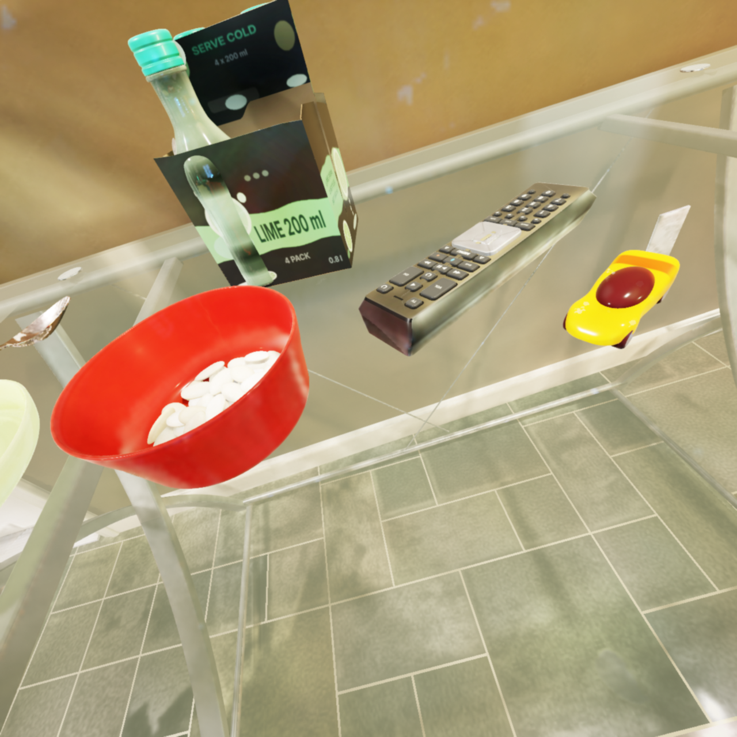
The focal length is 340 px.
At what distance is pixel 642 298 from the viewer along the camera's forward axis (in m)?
0.166

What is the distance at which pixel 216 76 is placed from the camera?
24.4 cm

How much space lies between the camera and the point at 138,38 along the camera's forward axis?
196mm

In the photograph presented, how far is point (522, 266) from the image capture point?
0.753 ft

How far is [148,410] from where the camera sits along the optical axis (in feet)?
0.668

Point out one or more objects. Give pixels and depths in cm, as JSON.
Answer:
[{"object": "small toy", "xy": [641, 273], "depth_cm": 17.2}, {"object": "remote control", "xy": [438, 298], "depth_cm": 19.0}, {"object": "spoon", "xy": [46, 322], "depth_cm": 34.9}, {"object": "red bowl", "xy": [112, 414], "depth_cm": 18.2}]

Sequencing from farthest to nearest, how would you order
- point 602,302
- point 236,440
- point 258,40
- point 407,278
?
point 258,40 > point 407,278 > point 602,302 > point 236,440

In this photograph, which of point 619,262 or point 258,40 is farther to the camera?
point 258,40

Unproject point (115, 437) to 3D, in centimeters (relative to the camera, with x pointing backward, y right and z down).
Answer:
(-17.5, -13.1, 3.6)

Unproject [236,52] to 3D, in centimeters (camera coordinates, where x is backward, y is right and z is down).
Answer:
(-23.4, -9.1, -21.9)

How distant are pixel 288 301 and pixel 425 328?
0.075m

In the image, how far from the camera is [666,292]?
18.1cm

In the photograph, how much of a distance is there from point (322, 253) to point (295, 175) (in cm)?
6.1

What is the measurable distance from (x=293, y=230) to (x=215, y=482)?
19.7 centimetres

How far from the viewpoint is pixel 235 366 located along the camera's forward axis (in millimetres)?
216

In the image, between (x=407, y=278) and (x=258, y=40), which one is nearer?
(x=407, y=278)

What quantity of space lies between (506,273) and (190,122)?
0.763 ft

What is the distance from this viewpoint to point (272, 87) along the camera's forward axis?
24.7 centimetres
